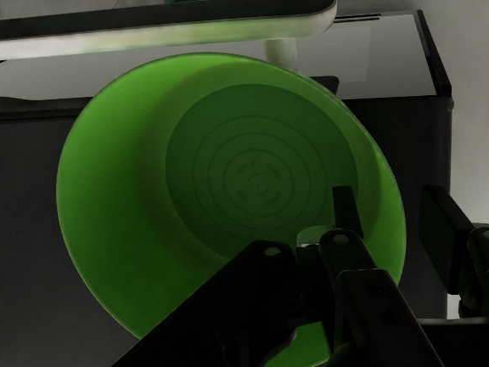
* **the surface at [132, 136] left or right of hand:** left
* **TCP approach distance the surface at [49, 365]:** 5.5 cm
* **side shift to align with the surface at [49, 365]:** 16.9 cm left
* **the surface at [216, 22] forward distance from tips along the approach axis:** 2.9 cm
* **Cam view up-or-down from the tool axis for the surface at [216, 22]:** up
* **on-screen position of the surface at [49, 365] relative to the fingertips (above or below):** below
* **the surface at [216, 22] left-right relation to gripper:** left
